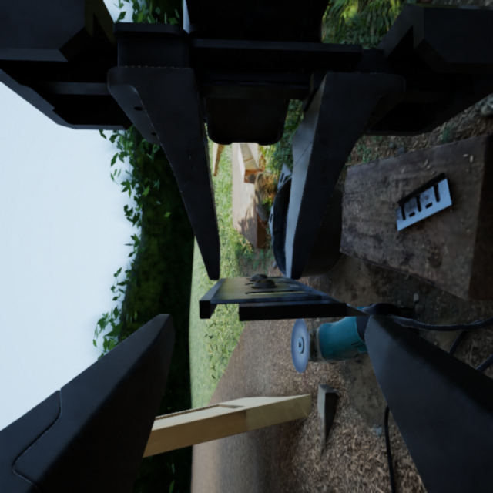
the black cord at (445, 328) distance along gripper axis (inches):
7
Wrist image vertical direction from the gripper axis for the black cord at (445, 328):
down
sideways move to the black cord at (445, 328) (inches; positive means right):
8
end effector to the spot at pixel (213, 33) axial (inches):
3
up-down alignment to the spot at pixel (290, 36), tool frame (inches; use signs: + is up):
3
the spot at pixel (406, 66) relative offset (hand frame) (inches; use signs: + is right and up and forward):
2, 3, 3
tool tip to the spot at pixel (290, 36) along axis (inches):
3
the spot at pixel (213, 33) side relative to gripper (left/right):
left
